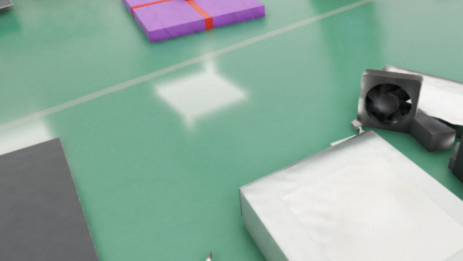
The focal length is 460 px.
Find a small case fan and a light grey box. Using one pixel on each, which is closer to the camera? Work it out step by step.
Small case fan: at (379, 100), depth: about 50.1 cm
Light grey box: at (336, 225), depth: about 35.2 cm
Comparison: 35.2 < 50.1
Answer: light grey box
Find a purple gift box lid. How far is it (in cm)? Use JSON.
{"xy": [150, 6], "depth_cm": 88.2}
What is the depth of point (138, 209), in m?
0.456
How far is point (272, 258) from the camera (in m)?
0.369
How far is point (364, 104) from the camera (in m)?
0.516
